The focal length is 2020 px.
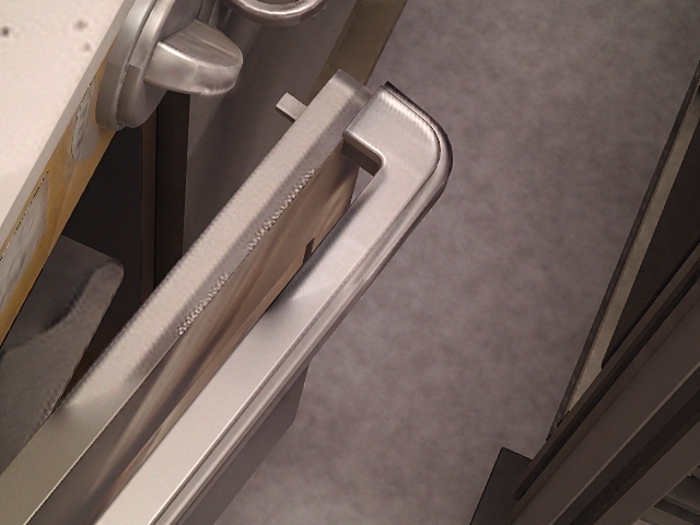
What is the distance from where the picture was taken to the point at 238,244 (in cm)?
61.8

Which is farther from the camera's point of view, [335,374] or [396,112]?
[335,374]

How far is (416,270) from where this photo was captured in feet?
3.63

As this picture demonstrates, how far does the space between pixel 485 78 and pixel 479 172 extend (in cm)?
5.8

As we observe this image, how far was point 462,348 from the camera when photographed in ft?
3.59

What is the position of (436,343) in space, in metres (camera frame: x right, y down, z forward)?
(0.047, 0.044, 1.093)

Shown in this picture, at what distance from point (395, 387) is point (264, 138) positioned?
17.6 cm

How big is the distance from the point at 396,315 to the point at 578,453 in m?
0.32

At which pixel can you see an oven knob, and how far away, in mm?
[170,48], 575 mm

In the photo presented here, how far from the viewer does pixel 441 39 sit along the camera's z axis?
1157 millimetres

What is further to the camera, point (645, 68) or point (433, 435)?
point (645, 68)

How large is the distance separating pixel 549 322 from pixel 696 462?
0.36 metres

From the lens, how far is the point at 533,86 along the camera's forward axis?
1152 mm

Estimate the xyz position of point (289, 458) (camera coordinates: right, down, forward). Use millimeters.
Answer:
(-32, 103, 1063)

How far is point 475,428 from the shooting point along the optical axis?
1.08 m

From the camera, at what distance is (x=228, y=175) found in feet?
3.00

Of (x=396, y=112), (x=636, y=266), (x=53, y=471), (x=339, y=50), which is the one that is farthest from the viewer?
(x=339, y=50)

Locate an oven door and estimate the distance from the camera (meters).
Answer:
[167, 410], 0.666 meters

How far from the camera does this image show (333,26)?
3.457 ft
